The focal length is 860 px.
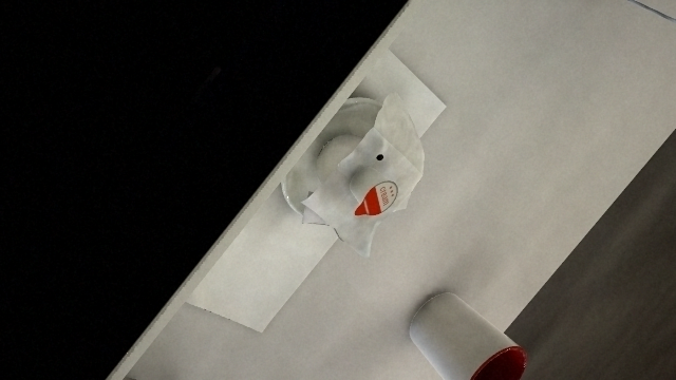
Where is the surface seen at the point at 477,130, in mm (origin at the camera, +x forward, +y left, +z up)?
(870, -142, 60)

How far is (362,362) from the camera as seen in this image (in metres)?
0.97

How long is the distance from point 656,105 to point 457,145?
32.2 centimetres

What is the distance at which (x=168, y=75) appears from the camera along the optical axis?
71.5 centimetres

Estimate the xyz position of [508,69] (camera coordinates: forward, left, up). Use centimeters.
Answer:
(84.6, -16.8, 11.9)

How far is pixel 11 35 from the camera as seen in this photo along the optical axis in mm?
898

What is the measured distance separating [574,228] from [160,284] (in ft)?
2.07

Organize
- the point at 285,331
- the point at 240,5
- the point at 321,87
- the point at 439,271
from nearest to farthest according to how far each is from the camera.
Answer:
the point at 321,87 → the point at 240,5 → the point at 285,331 → the point at 439,271

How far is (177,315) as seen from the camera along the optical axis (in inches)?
30.20

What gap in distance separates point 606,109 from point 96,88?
56.6cm

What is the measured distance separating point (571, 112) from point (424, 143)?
8.34 inches

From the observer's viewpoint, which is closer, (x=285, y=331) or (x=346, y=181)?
(x=346, y=181)

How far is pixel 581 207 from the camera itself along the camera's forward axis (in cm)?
106.5

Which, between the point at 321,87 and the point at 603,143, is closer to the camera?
the point at 321,87

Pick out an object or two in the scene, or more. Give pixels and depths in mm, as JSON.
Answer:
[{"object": "white mug", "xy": [447, 350], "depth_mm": 931}, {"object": "white packet", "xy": [378, 192], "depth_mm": 704}, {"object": "crumpled napkin", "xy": [326, 210], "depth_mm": 721}]

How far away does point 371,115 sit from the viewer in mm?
754

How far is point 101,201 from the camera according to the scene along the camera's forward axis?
2.324 ft

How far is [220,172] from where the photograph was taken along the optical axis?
2.059 ft
